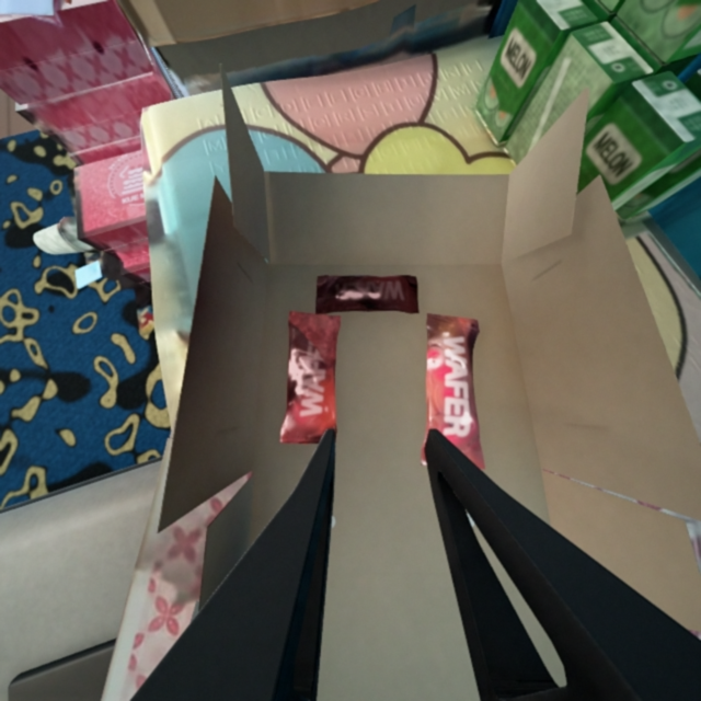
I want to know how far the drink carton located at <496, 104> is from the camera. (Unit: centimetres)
20.7 cm
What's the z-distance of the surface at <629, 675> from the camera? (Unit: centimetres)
2.9 cm
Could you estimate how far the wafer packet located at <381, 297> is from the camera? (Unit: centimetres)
16.6 cm
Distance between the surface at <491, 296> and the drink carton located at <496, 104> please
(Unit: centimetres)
18.2 cm
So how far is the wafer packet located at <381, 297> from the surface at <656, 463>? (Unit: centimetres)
15.2 cm
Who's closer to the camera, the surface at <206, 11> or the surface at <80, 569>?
the surface at <206, 11>
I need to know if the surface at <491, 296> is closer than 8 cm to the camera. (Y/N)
N
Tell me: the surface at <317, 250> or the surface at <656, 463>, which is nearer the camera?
the surface at <656, 463>
